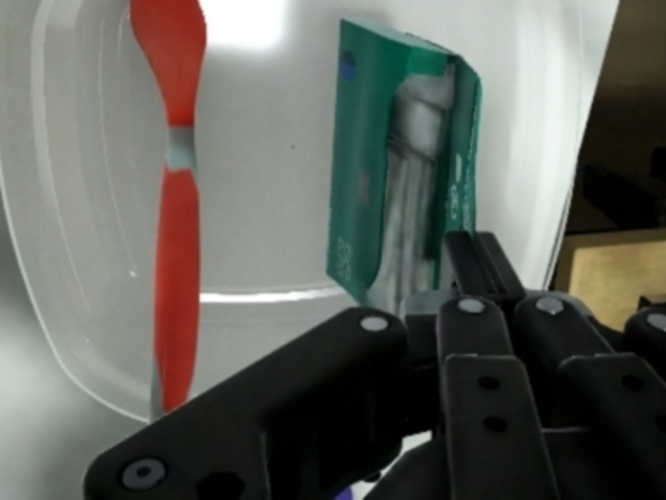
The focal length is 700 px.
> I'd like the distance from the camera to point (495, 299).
Close to 133 millimetres.
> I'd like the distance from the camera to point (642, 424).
Close to 87 millimetres.
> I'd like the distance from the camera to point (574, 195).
Close to 1348 millimetres.
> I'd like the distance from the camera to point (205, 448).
Close to 90 millimetres.
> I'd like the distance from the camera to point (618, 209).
Close to 634 millimetres.
